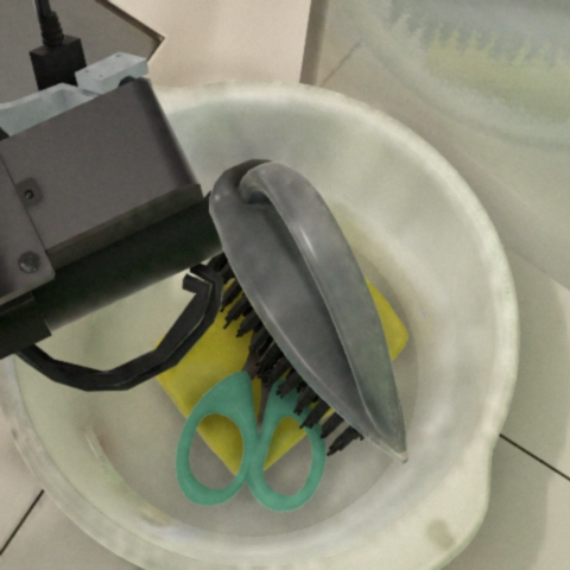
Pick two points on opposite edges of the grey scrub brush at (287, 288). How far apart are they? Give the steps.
True size ≈ 12.2 cm
Edge pixels: (235, 166), (352, 439)
Apparent size = √((352 − 235)² + (439 − 166)²) = 297 px
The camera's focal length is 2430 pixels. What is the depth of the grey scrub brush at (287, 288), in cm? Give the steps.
Distance from the camera = focal length × true size / apparent size = 2430 × 12.2 / 297 = 99.8 cm
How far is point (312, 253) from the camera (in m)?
0.945
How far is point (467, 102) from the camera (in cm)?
95.0
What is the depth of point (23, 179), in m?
0.700
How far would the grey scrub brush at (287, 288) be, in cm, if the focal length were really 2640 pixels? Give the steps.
Distance from the camera = focal length × true size / apparent size = 2640 × 12.2 / 297 = 108.4 cm
